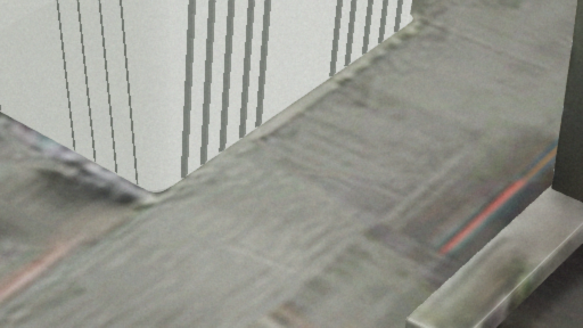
Measured from the camera, the spot at pixel column 475, row 31 is 8.2 feet away.
The distance between the camera and the spot at pixel column 179, row 197 comes out to 7.3 feet.
Between the spot at pixel column 361, row 269 and the spot at pixel column 50, row 196, the distance is 1.2 feet.
The estimated depth of the spot at pixel column 50, row 196 from the camera is 7.2 feet.
Seen from the camera, the spot at pixel column 14, row 218 lies at a depth of 7.1 feet.
Relative to the camera, the spot at pixel column 361, row 269 sits at a depth of 7.0 feet.
The distance between the camera and the spot at pixel column 215, row 272 comes out to 6.9 feet.
The photo places the spot at pixel column 375, row 183 at a depth of 7.4 feet.
